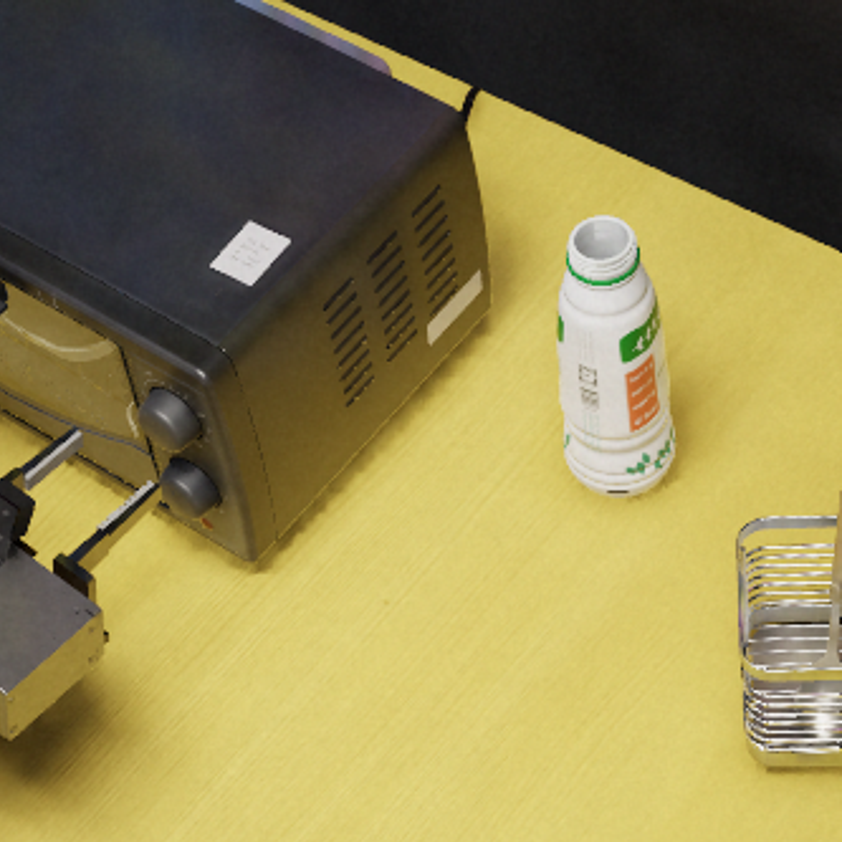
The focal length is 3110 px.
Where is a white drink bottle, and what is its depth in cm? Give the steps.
Position in the image: (603, 405)
Edges: (559, 361), (664, 351)
Size in pixels = √((664 - 559)² + (361 - 351)²) = 105 px
Real size ≈ 5.9 cm
Depth = focal length × real size / size in pixels = 3110 × 5.9 / 105 = 174.8 cm
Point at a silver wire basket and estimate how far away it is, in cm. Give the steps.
Position in the image: (777, 716)
Edges: (785, 515), (793, 766)
Size in pixels = √((793 - 785)² + (766 - 515)²) = 251 px
Real size ≈ 13.5 cm
Depth = focal length × real size / size in pixels = 3110 × 13.5 / 251 = 167.3 cm
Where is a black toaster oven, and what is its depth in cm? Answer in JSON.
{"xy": [185, 238], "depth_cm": 173.1}
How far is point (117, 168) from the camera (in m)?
1.773
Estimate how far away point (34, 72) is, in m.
1.832
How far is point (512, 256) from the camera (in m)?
1.947
